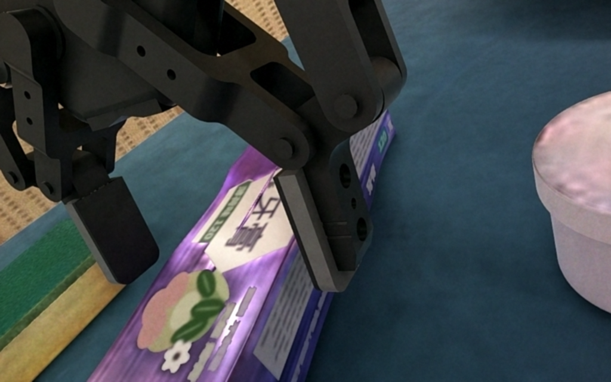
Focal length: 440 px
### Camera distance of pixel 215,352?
about 126 mm

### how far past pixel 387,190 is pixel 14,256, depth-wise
about 123 mm

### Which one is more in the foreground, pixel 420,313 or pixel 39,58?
pixel 39,58

